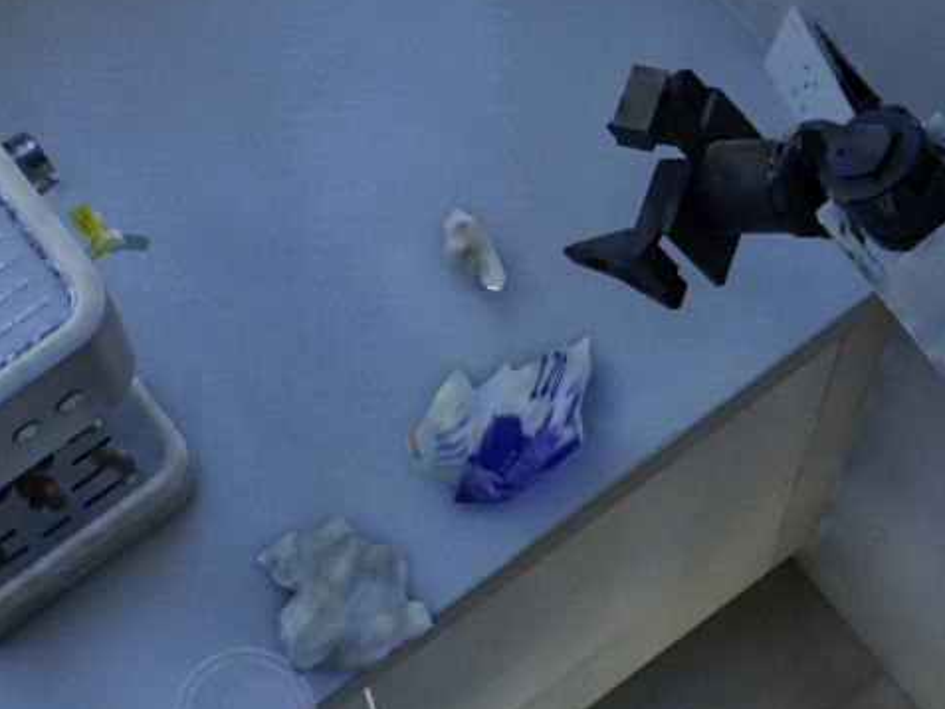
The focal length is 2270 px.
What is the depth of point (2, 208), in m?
1.215
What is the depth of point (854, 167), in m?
1.277
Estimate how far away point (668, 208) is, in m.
1.355
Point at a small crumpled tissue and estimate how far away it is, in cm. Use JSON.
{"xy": [476, 256], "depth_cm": 148.3}
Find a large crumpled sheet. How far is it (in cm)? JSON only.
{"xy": [367, 581], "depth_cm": 141.3}
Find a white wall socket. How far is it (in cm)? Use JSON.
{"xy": [813, 76], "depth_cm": 147.2}
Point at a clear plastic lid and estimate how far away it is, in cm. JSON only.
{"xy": [250, 698], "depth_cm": 139.1}
